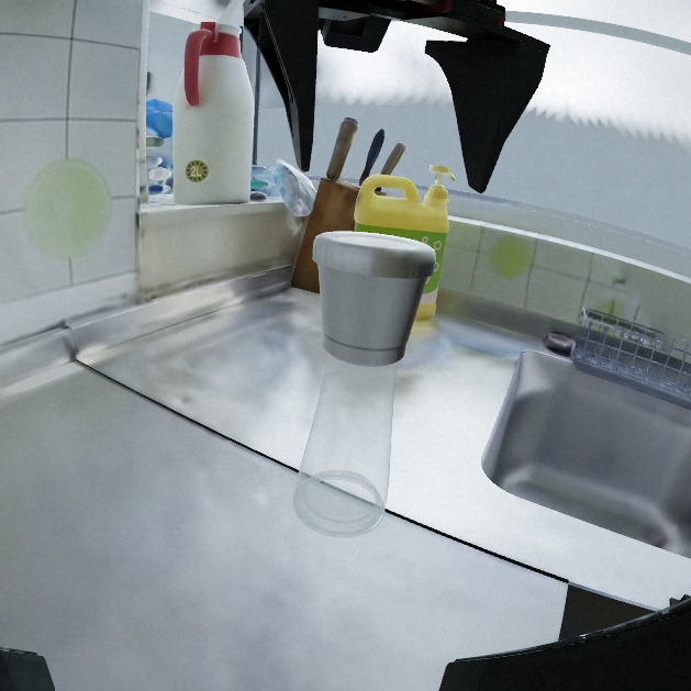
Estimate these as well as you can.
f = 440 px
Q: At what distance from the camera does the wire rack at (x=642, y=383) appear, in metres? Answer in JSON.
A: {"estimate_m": 0.568}
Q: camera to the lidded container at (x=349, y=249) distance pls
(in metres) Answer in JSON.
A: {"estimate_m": 0.199}
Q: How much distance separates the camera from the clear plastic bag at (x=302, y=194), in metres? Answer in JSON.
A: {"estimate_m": 0.724}
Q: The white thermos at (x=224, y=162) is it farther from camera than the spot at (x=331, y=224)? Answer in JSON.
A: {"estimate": false}
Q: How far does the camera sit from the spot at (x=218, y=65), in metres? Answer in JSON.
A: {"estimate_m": 0.560}
